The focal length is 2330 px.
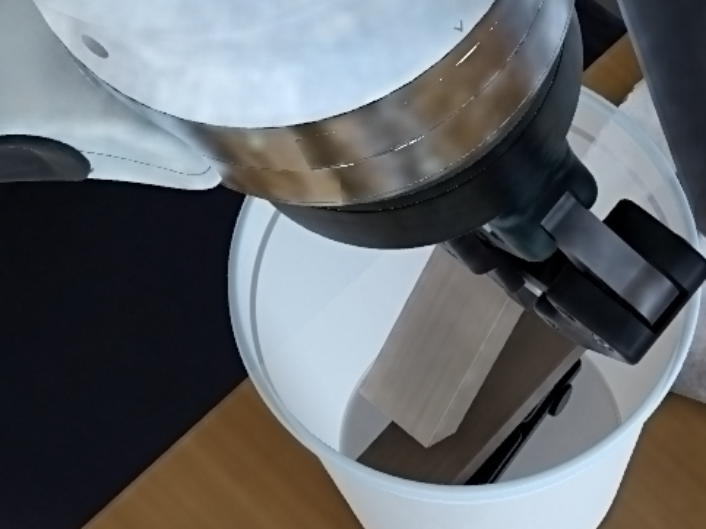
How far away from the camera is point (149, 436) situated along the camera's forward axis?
1272mm

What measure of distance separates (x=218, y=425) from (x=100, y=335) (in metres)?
0.604

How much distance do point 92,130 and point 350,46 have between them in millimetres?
58

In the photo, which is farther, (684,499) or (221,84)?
(684,499)

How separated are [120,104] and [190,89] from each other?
1.17 inches

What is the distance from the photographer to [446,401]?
0.604 m

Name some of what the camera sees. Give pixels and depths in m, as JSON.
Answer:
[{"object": "wooden block", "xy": [426, 348], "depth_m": 0.604}]

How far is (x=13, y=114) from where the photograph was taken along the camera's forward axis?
1.291 ft

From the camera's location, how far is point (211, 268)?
51.53 inches

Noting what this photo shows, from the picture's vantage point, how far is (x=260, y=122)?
14.27 inches

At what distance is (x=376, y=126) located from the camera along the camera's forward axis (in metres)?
0.373

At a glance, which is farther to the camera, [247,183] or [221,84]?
[247,183]

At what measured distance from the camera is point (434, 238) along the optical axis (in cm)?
45.5

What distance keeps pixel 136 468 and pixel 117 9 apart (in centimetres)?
96.3

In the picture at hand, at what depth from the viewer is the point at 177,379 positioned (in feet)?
4.213

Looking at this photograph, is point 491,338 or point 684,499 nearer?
point 491,338

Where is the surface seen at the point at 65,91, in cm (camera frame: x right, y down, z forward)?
(-4.7, -2.8, 38.9)

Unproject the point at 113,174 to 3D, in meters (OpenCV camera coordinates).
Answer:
(-0.042, -0.016, 0.415)
